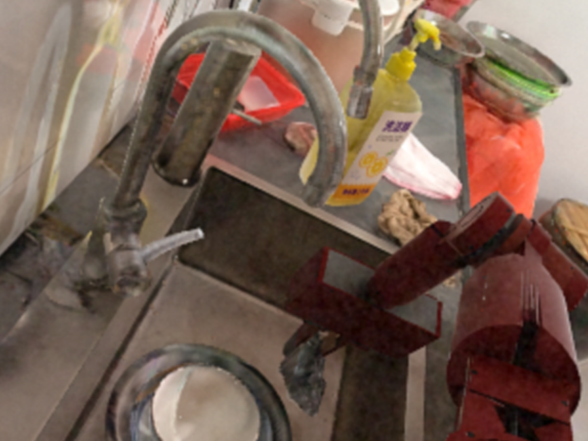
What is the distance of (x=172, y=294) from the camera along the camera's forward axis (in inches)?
35.63

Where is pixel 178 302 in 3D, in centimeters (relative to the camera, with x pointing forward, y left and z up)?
(90.0, 16.9, -12.1)

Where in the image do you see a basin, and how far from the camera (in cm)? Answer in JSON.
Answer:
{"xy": [501, 62], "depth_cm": 173.0}

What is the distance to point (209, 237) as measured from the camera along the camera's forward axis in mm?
930

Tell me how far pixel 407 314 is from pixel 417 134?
69.1 centimetres

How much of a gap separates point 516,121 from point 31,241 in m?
1.552

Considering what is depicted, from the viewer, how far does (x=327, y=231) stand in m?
0.882

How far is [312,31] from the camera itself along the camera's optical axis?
0.992m

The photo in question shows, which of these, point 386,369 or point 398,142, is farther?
point 398,142

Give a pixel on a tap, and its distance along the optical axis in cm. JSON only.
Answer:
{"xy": [128, 224], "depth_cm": 57.2}

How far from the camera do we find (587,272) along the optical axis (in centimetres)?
192.7

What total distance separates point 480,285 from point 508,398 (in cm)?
9.8

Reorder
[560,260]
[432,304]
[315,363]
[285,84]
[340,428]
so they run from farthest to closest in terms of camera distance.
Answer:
[285,84], [340,428], [315,363], [432,304], [560,260]

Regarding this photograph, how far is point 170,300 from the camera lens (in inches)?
35.28

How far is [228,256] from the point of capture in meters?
0.943

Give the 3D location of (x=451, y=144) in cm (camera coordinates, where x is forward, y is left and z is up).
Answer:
(125.5, -33.0, 15.9)

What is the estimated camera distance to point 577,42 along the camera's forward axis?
6.595 ft

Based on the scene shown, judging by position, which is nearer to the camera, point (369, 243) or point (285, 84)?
point (369, 243)

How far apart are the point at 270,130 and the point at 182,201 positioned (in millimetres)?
270
